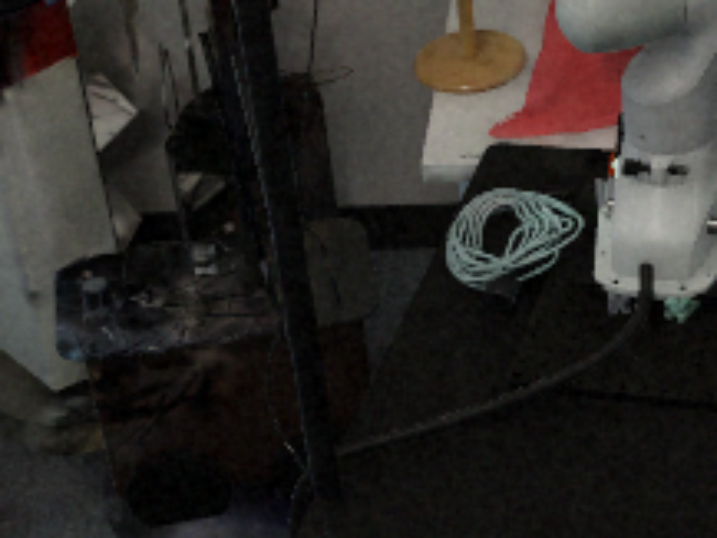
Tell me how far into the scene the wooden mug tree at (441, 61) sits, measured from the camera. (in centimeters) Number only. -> 345
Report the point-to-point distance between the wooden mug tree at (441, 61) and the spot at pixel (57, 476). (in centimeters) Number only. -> 104
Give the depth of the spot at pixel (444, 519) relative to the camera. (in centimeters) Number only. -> 259
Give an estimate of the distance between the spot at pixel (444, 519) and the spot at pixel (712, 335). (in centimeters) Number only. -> 42
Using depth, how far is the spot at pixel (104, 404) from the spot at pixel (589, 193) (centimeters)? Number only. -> 96
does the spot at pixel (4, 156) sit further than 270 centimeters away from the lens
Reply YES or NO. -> YES.
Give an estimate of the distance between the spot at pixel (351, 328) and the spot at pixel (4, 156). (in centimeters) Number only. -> 60
